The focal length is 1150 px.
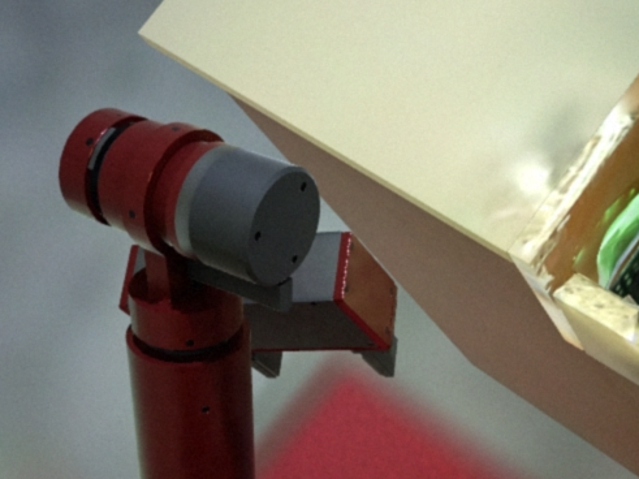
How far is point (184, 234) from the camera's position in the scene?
0.52 metres

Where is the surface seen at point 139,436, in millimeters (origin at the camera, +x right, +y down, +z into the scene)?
(-94, 104, 603)

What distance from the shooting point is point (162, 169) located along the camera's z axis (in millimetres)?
529

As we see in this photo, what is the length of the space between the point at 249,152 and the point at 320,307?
0.522ft

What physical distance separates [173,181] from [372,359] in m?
0.28

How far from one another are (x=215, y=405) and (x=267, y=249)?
0.354 feet

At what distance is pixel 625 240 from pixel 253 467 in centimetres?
32.0

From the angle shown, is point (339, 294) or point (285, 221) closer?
point (285, 221)

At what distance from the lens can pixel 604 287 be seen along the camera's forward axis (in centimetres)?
78.0

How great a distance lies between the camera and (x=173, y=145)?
0.53m

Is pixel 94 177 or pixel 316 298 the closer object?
pixel 94 177

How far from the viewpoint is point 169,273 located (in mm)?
556

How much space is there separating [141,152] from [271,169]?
65mm

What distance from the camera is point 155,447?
0.59 meters

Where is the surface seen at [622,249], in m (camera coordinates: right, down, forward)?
(0.211, 0.007, 0.789)

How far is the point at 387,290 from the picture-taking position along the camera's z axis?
71.2 centimetres

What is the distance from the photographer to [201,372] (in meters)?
0.57

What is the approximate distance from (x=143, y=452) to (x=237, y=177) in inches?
7.04

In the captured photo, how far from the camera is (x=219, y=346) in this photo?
0.58 meters

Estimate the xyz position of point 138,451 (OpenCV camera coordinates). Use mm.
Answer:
(-97, 113, 613)

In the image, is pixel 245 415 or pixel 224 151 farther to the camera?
pixel 245 415

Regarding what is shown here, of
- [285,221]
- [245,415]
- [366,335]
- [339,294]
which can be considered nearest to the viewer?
[285,221]

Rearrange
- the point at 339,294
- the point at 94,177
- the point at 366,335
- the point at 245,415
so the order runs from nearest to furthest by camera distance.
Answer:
the point at 94,177 → the point at 245,415 → the point at 339,294 → the point at 366,335
